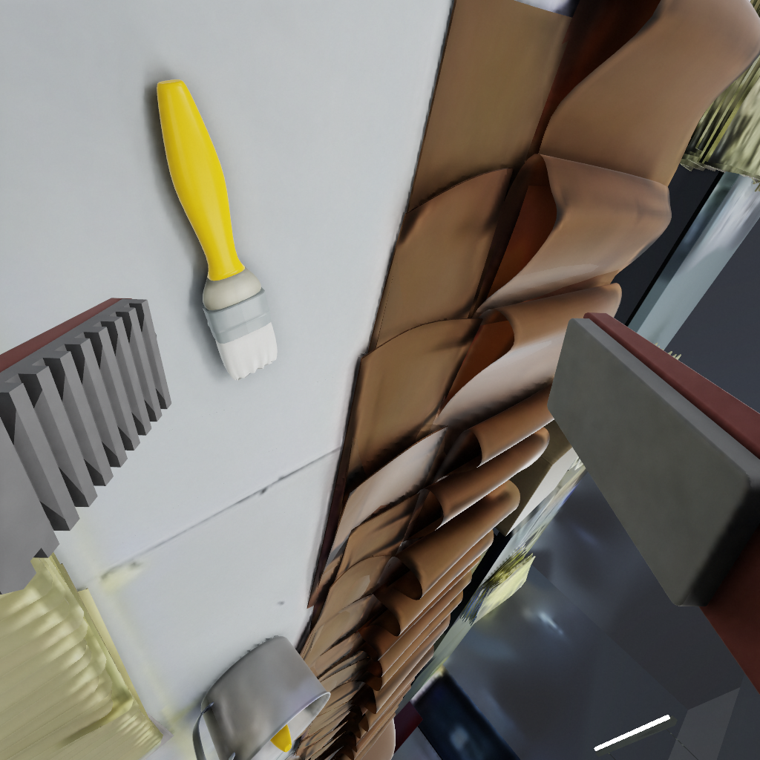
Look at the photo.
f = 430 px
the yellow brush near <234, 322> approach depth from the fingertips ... 135 mm
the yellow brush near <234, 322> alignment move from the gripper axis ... 69 mm left, 45 mm down
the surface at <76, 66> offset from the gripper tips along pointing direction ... 98 mm
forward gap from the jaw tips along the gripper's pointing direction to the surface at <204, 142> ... 118 mm
